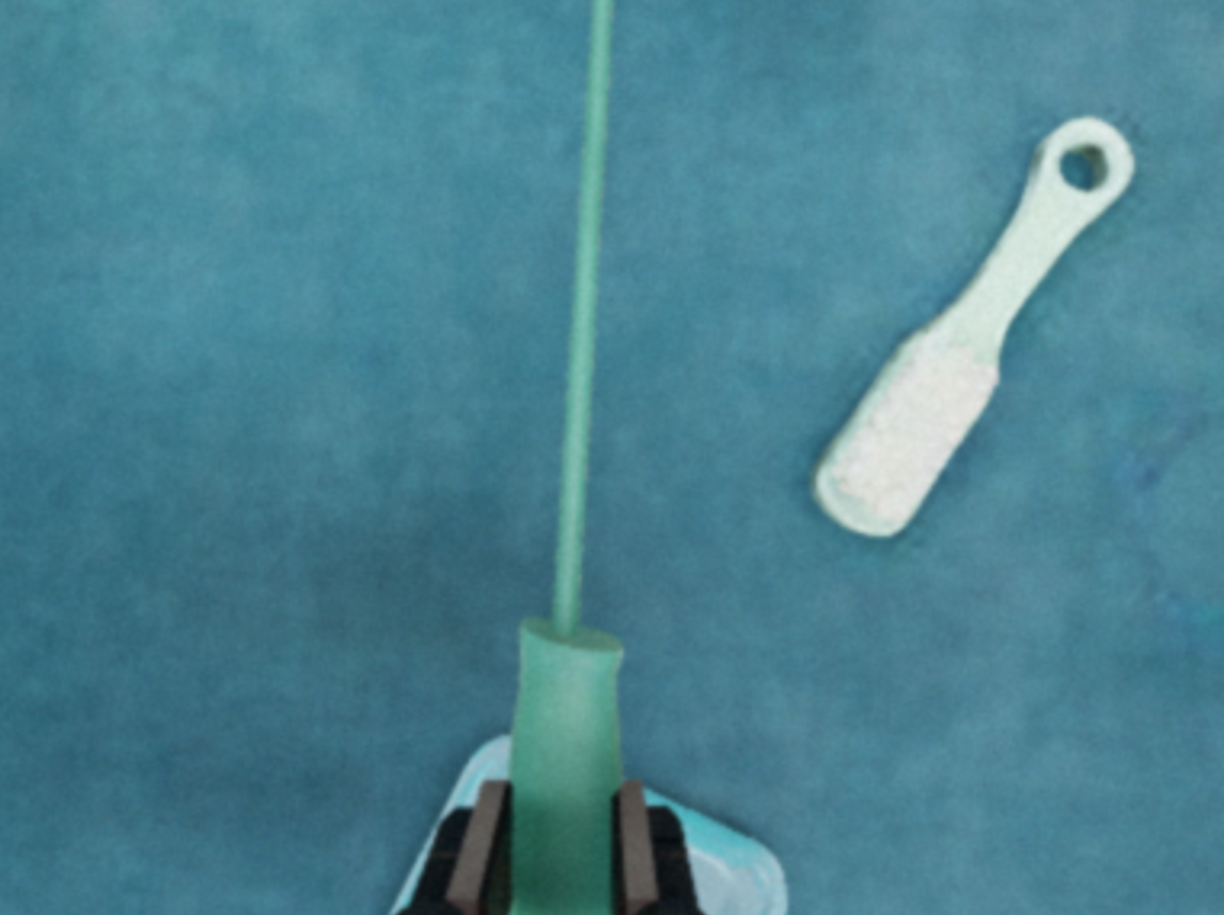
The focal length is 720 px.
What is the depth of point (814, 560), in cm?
24.9
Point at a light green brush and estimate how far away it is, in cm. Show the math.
Location: (888, 457)
Edges: (841, 522), (1106, 125)
Apparent span = √((1106 - 841)² + (522 - 125)²) = 477 px
Actual span ≈ 16.3 cm
Depth = focal length × actual span / apparent span = 720 × 16.3 / 477 = 24.6 cm
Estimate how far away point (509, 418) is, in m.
0.251
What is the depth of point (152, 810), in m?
0.246
